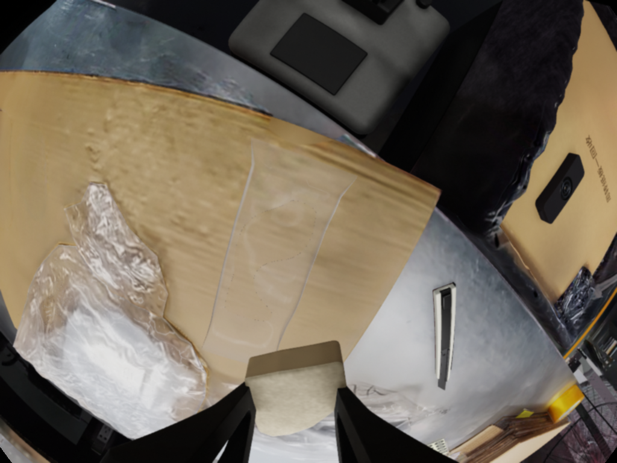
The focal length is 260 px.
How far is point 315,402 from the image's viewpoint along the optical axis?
0.094 metres

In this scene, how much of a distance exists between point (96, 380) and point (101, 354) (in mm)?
44

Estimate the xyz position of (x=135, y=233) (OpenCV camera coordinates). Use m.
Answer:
(-0.135, 0.001, 0.171)

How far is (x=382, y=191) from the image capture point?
0.531ft

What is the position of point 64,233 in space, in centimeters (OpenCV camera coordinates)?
(-23.5, 0.2, 17.1)

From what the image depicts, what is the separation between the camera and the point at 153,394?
0.657ft

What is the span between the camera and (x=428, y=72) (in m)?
0.694

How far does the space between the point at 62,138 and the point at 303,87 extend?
56.1cm

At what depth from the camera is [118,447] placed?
3.3 cm

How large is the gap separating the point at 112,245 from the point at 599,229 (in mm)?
780

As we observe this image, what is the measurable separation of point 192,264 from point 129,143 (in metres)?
0.102

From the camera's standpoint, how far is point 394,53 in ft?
1.753

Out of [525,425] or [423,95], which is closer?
[525,425]

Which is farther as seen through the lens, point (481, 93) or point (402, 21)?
point (402, 21)

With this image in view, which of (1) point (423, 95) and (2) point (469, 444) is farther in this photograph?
(1) point (423, 95)

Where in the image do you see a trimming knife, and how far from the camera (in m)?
(441, 341), 0.209 m

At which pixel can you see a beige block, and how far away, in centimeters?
[299,403], 9.4 centimeters

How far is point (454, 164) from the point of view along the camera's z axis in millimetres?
365

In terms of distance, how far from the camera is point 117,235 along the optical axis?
167 millimetres
